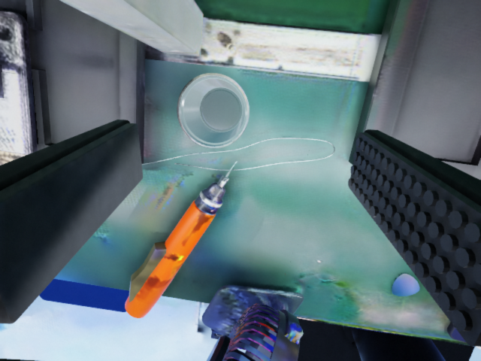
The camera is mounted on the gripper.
The fingertips will meet the orange screwdriver seen at (150, 291) after a gripper-frame move of 11.3 cm left, 22.2 cm down and 14.9 cm forward.
The fingertips will meet the surface at (328, 16) after a gripper-frame move of 7.7 cm right, 6.8 cm up and 21.3 cm forward.
The fingertips will meet the dark blue desk fan seen at (258, 313) after a gripper-frame move of 1.2 cm right, 19.3 cm down and 9.5 cm forward.
The fingertips will meet the surface at (72, 56) after a gripper-frame move of 18.0 cm left, 3.3 cm up and 20.6 cm forward.
The approach depth from the fingertips to the empty clear cup seen at (206, 105) is about 20.2 cm.
Looking down the gripper's axis, the fingertips are behind the surface at (417, 107) by 17.7 cm.
